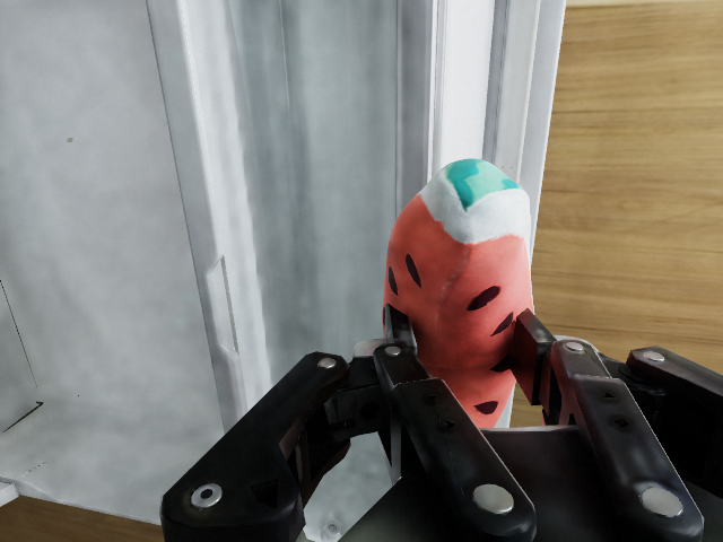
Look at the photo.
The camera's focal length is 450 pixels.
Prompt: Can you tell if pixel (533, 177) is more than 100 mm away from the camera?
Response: yep

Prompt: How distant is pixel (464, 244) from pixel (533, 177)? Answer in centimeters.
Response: around 20.0 cm

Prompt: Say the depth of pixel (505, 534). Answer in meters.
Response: around 0.066 m

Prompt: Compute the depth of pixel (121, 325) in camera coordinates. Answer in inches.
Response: around 16.3 in

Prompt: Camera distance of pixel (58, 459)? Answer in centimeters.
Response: around 42.7 cm

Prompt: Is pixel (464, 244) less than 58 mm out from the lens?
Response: nope

